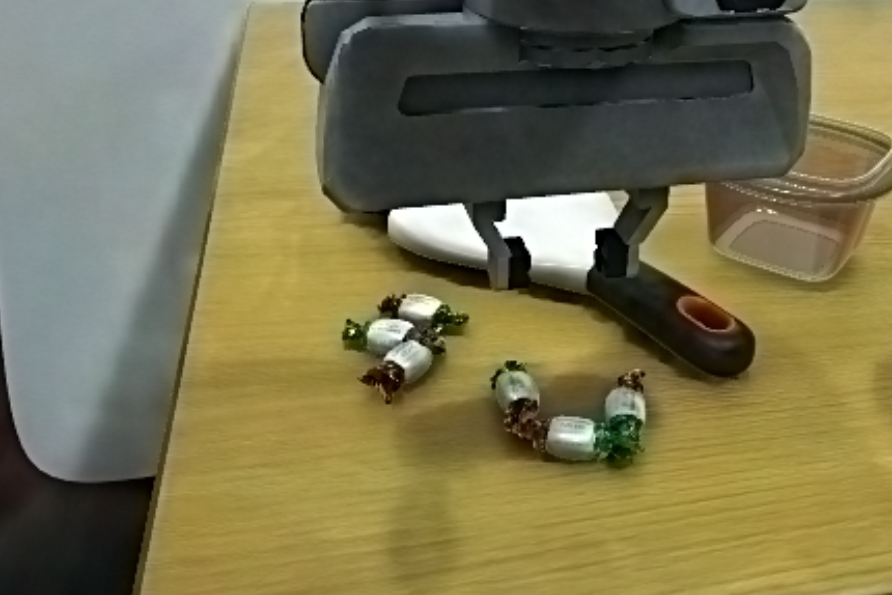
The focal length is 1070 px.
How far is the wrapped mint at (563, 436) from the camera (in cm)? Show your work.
Real span ≈ 5.5 cm
Opposite edges: (514, 429), (636, 447)
Span in pixels = √((636 - 514)² + (447 - 429)²) = 123 px
Distance from the camera = focal length × real span / span in pixels = 1070 × 5.5 / 123 = 47.8 cm
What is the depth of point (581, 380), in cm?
54.4
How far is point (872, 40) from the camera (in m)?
1.15
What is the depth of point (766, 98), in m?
0.44
